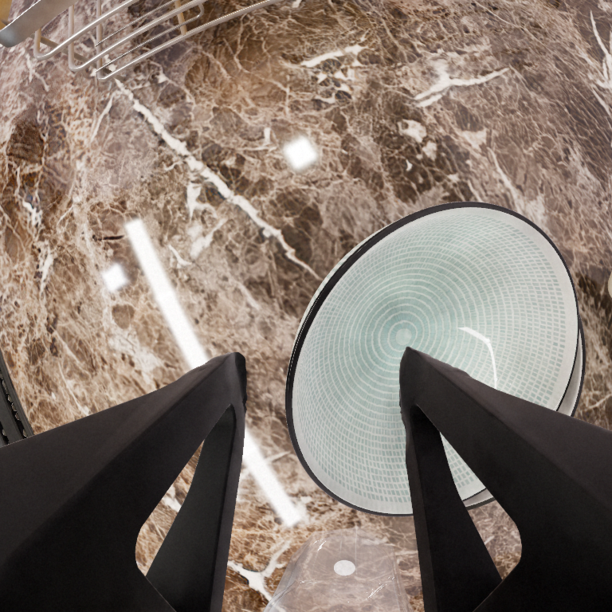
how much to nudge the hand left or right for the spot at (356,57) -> Right by 2.4 centimeters.
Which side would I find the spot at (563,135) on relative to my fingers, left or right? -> Right.
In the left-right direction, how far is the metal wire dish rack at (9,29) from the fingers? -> Left by 14.2 centimeters.
